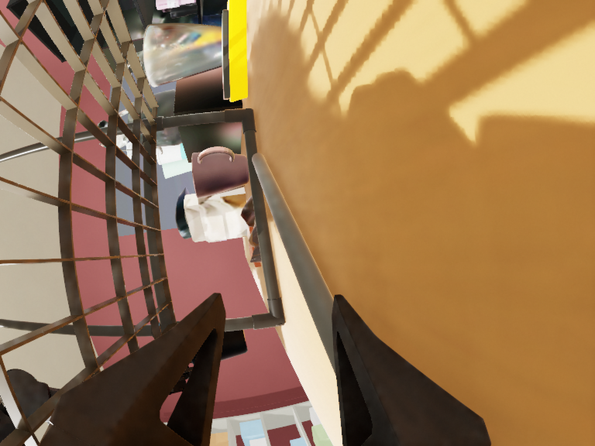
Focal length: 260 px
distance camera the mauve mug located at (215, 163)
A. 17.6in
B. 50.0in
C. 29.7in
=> A
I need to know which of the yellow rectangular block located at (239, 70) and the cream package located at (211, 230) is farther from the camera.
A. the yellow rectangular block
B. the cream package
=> B
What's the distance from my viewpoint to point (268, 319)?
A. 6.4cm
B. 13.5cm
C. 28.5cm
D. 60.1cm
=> C
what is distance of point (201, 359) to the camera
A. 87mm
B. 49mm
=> A
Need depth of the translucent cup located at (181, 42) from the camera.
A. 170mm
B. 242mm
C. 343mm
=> C
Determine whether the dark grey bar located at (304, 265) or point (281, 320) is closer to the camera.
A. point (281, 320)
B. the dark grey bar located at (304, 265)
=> B
